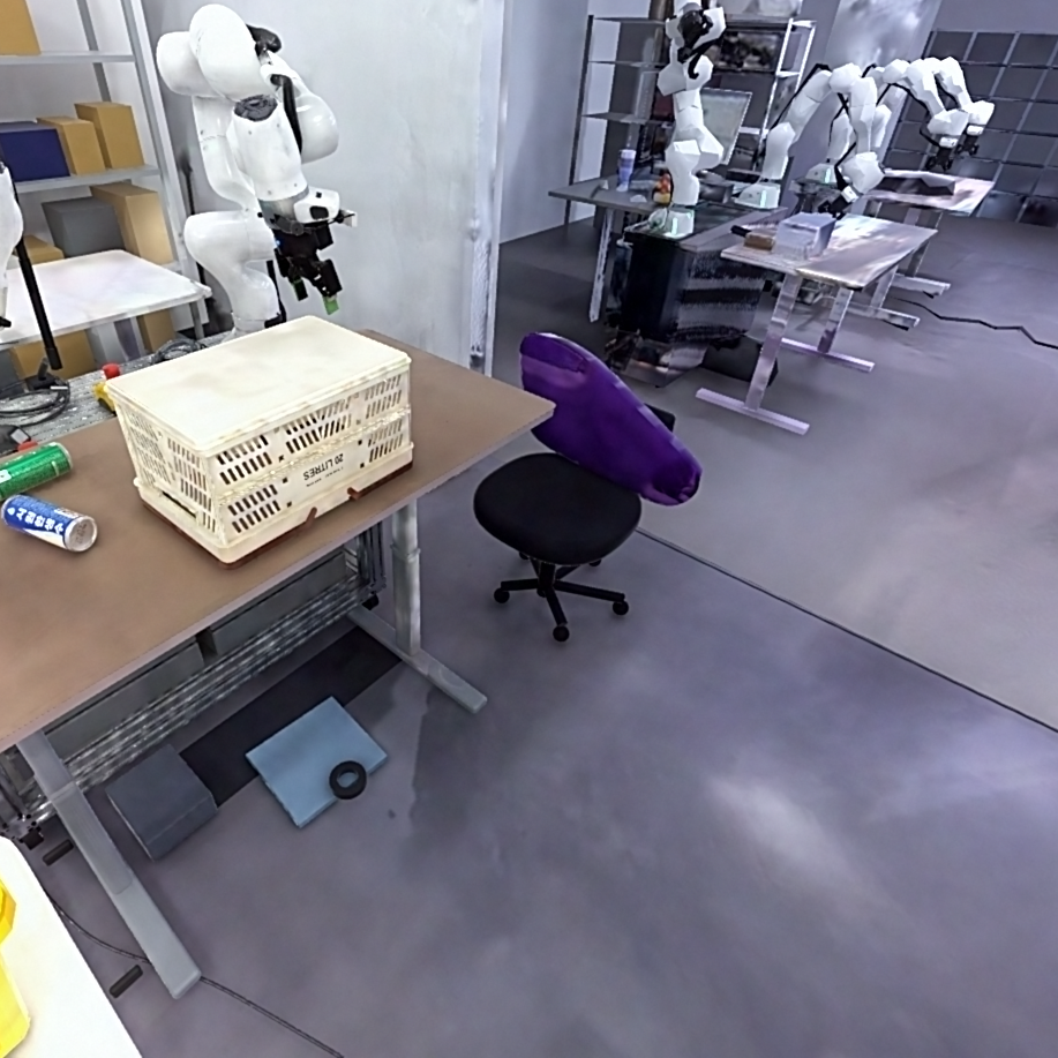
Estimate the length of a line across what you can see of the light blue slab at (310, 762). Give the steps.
Physical size ≈ 26.0 cm
Opposite edges: (272, 792), (359, 725)
Size in pixels = √((359 - 272)² + (792 - 725)²) = 110 px
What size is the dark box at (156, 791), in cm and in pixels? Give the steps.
Physical size ≈ 20.6 cm
Opposite edges: (137, 765), (187, 835)
Size in pixels = √((187 - 137)² + (835 - 765)²) = 86 px
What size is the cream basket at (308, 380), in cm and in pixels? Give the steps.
Physical size ≈ 44.7 cm
Opposite edges: (137, 486), (409, 397)
Size in pixels = √((409 - 137)² + (486 - 397)²) = 286 px
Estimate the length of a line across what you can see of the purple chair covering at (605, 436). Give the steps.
Physical size ≈ 61.5 cm
Opposite edges: (519, 350), (674, 505)
Size in pixels = √((674 - 519)² + (505 - 350)²) = 219 px
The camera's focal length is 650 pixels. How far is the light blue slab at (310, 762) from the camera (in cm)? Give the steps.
Depth = focal length × physical size / size in pixels = 650 × 26.0 / 110 = 153.6 cm
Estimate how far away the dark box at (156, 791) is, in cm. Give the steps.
Depth = focal length × physical size / size in pixels = 650 × 20.6 / 86 = 155.7 cm
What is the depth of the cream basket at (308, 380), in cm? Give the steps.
Depth = focal length × physical size / size in pixels = 650 × 44.7 / 286 = 101.6 cm
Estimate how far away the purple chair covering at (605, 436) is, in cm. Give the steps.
Depth = focal length × physical size / size in pixels = 650 × 61.5 / 219 = 182.5 cm
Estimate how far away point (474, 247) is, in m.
2.289
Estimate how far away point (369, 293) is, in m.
2.764
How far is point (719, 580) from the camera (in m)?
2.221
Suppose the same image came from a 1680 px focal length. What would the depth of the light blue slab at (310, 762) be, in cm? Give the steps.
Depth = focal length × physical size / size in pixels = 1680 × 26.0 / 110 = 397.1 cm
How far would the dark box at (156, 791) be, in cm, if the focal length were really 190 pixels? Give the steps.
Depth = focal length × physical size / size in pixels = 190 × 20.6 / 86 = 45.5 cm
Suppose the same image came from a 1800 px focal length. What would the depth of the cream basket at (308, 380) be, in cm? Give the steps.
Depth = focal length × physical size / size in pixels = 1800 × 44.7 / 286 = 281.3 cm
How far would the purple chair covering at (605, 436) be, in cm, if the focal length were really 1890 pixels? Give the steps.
Depth = focal length × physical size / size in pixels = 1890 × 61.5 / 219 = 530.8 cm
